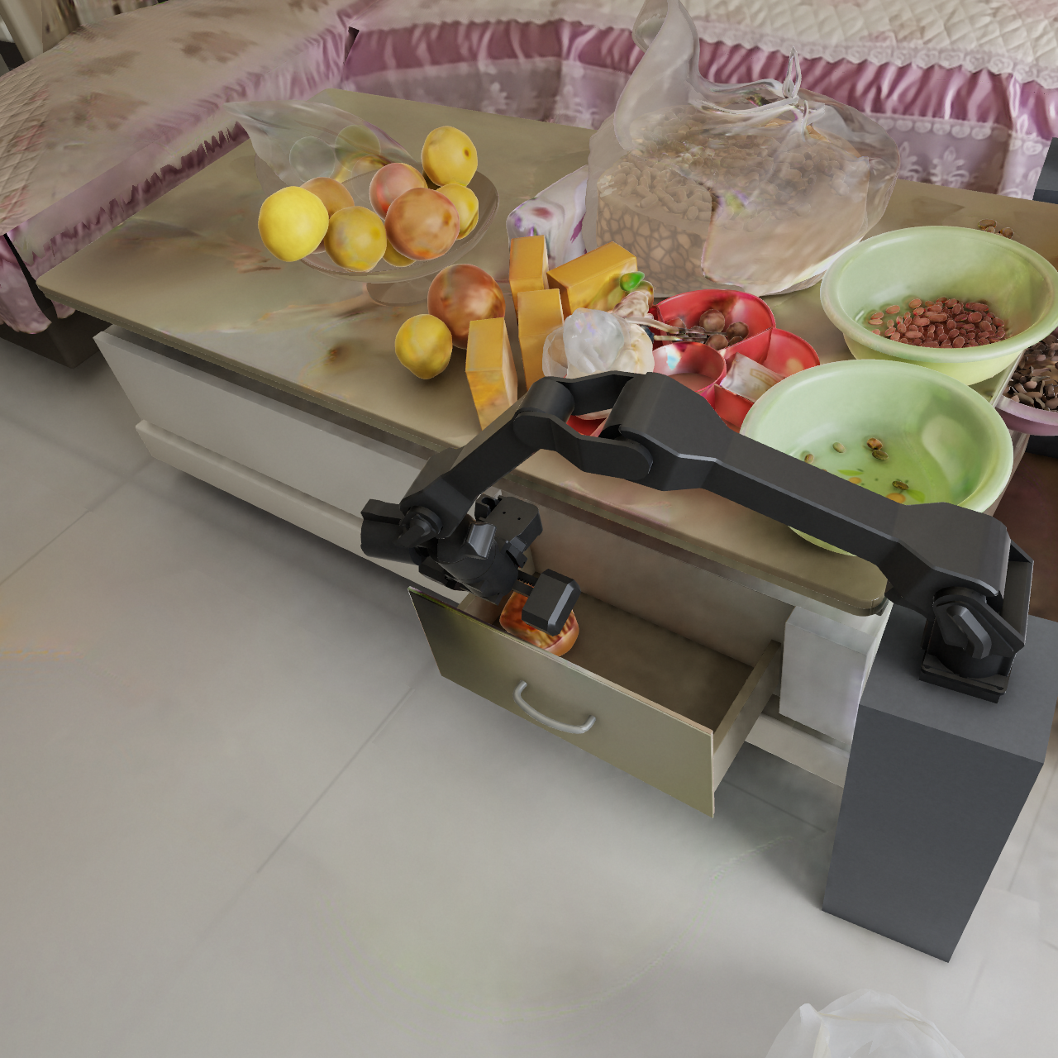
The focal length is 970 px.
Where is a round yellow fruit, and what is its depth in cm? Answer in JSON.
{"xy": [358, 230], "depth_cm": 114.2}
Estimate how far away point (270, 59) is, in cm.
218.2
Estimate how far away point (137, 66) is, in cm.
218.4
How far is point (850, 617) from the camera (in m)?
1.008
